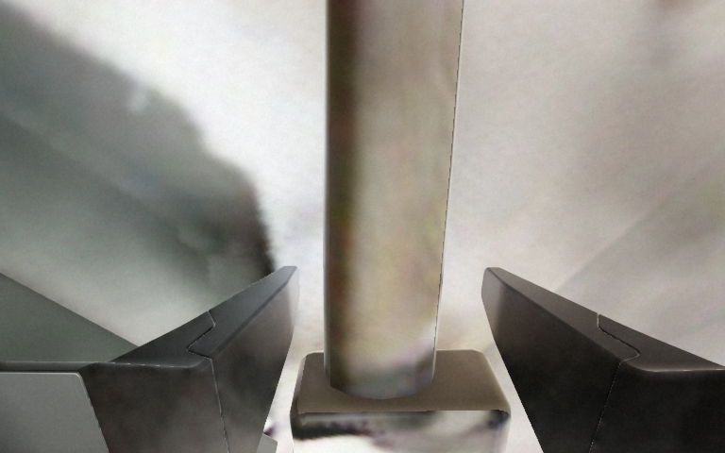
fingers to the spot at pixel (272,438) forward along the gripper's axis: 0.007 metres
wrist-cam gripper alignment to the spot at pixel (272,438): left: 0.045 metres, down: 0.077 metres
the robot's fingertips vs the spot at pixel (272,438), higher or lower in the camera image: higher
